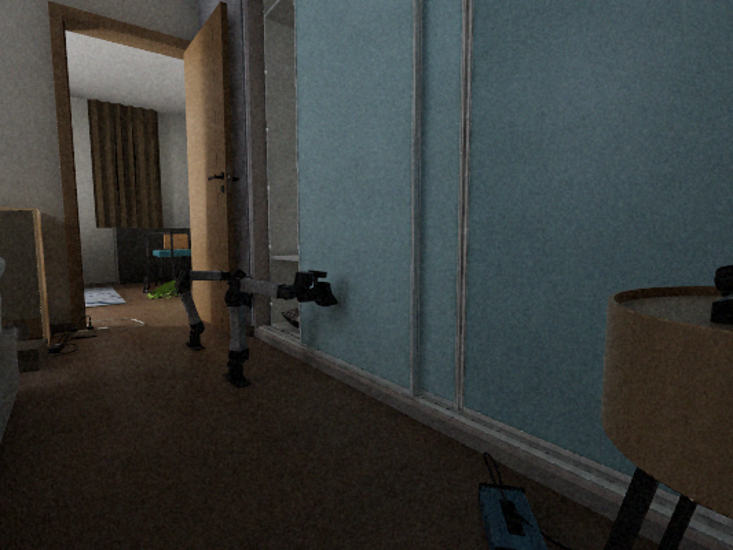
Camera-to-point at column 307, row 312 range?
A: 1.9 m
B: 4.0 m
-> A
Tell me the distance from the viewpoint to the point at column 222, row 502.
A: 0.5 m
B: 0.3 m
C: 0.2 m
D: 0.9 m
-> D
What's the depth of the wooden door at column 215, row 117 in this frame?
A: 4.9 m
B: 1.2 m
C: 2.4 m
-> C
How far away does the point at column 257, row 332 sit from the point where this was shot?
A: 1.3 m
B: 2.4 m
-> B
